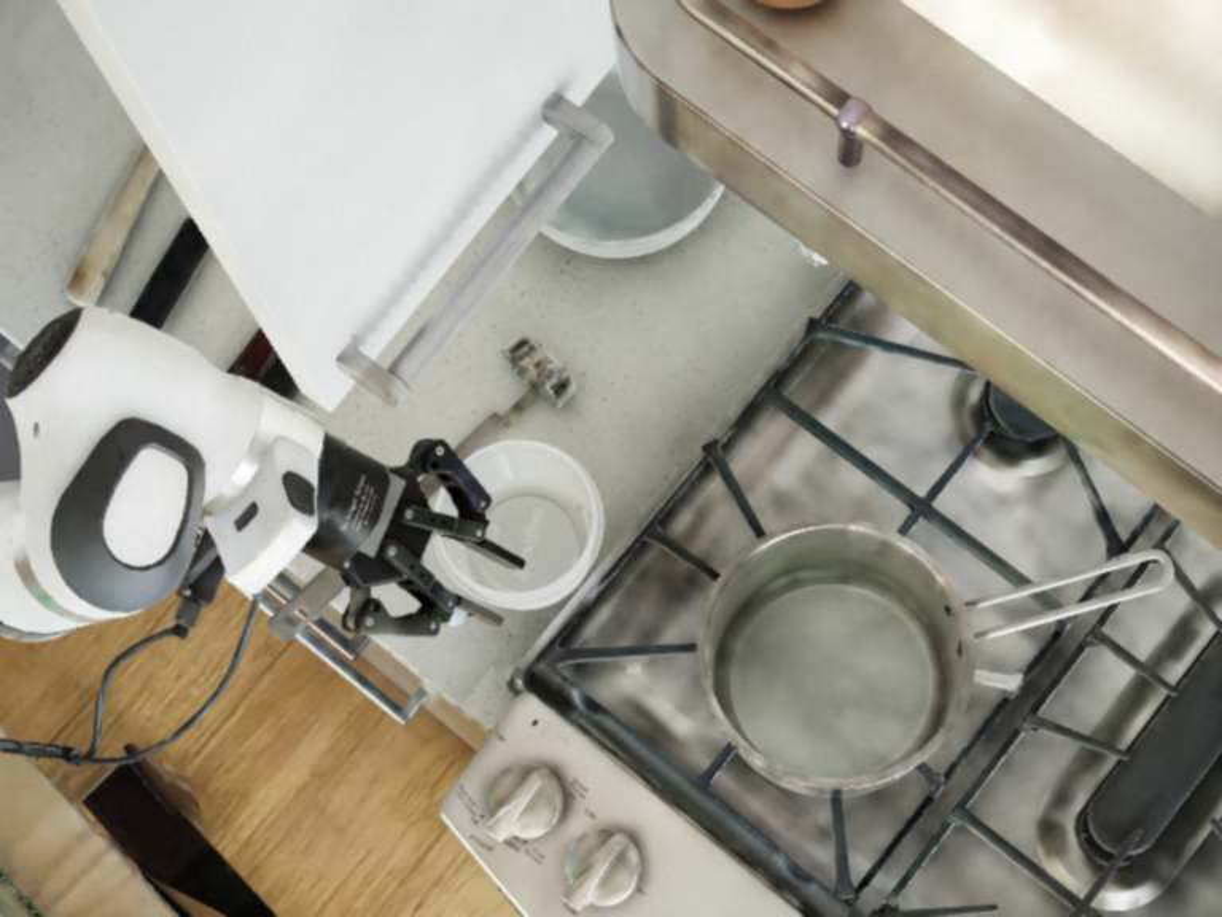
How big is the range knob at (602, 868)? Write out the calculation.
True size ≈ 5.2 cm
Edge pixels: (599, 905), (606, 828)
Size in pixels = sqrt((606 - 599)^2 + (905 - 828)^2) = 77 px
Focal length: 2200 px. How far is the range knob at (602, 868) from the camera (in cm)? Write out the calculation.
Distance = focal length * true size / size in pixels = 2200 * 5.2 / 77 = 148.6 cm
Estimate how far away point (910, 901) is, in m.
1.510
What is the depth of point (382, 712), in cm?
244.9
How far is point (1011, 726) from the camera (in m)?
1.541
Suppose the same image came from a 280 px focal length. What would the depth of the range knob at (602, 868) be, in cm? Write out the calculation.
Distance = focal length * true size / size in pixels = 280 * 5.2 / 77 = 18.9 cm
